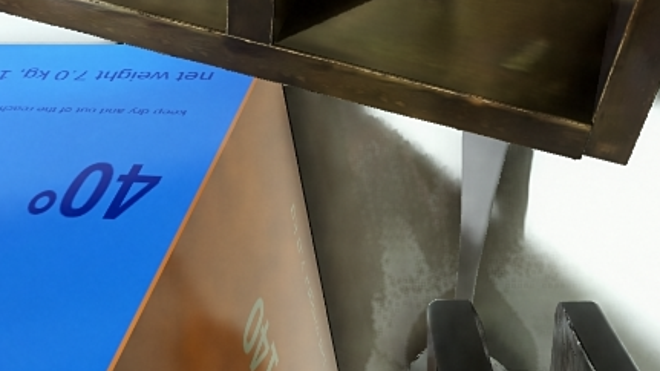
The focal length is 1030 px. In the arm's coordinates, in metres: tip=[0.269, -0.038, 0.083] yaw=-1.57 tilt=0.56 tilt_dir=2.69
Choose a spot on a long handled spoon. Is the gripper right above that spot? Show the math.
Long handled spoon: pixel (484, 172)
Going straight down, the gripper lands at: (571, 39)
Gap right in the picture ~ -0.014 m
Gap up in the picture ~ -0.035 m
Picture right, in the arm's axes = (cos(yaw), sin(yaw)) = (cos(-1.57), sin(-1.57)) = (0.001, -1.000)
Picture up, in the arm's axes = (-sin(yaw), cos(yaw)) = (1.000, 0.001)
Move = gap right * picture right + gap up * picture up = -0.014 * (0.001, -1.000) + (-0.035) * (1.000, 0.001) = (-0.035, 0.014) m
New position = tip + move = (0.269, -0.038) + (-0.035, 0.014) = (0.234, -0.024) m
Length of the move = sqrt((-0.035)**2 + 0.014**2) = 0.038 m
Lined up (within 0.02 m)? 0.038 >= 0.02, so no
